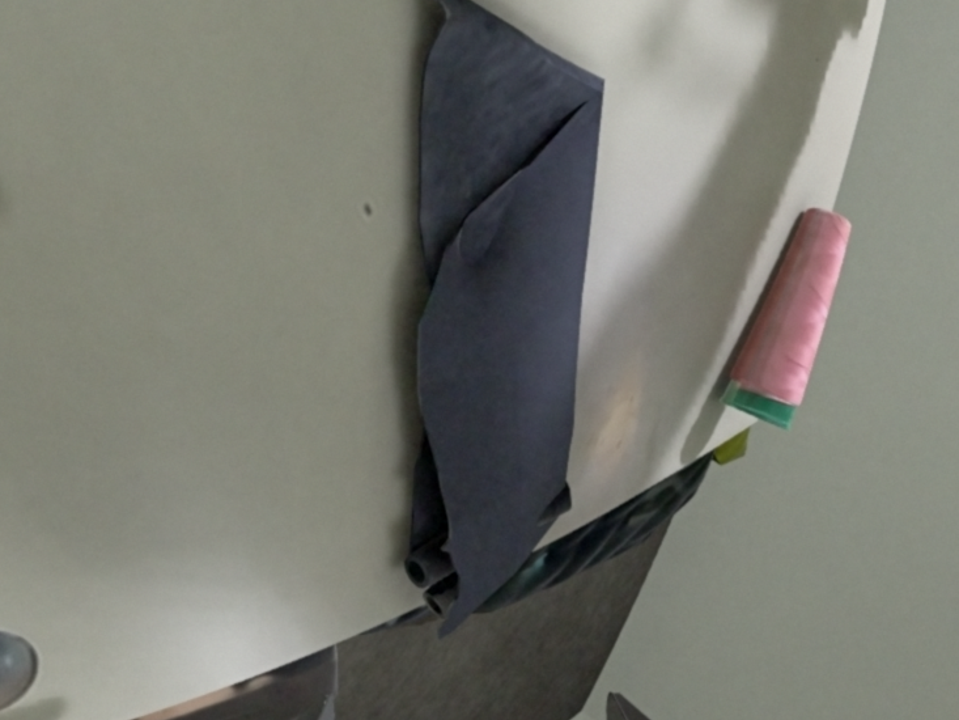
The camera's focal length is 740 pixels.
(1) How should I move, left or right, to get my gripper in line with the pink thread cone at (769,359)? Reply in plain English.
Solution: I'm going with right.
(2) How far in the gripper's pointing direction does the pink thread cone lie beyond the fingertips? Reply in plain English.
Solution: 21.7 cm or so.
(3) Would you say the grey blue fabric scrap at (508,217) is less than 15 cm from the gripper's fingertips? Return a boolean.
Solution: true
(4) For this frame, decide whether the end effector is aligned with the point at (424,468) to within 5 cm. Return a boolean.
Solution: true
